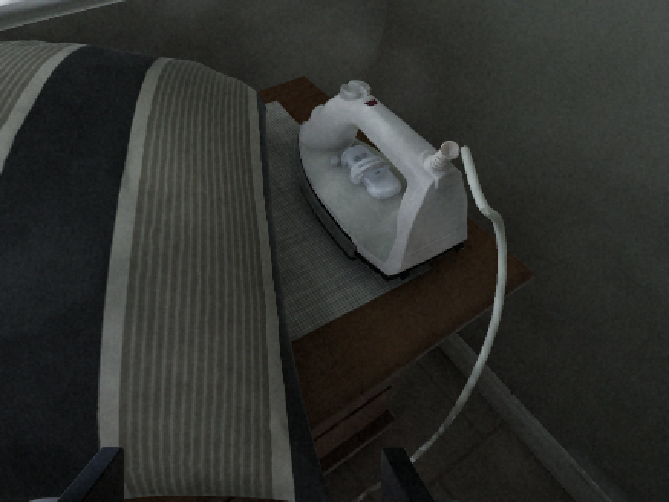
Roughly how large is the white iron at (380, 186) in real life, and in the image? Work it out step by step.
Physical size ~ 22.6 cm
Opposite edges: (298, 131), (463, 242)
Apparent size = sqrt((463 - 298)**2 + (242 - 131)**2) = 199 px
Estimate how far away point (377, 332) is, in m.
0.433
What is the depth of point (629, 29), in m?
0.525
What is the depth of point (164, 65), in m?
0.427
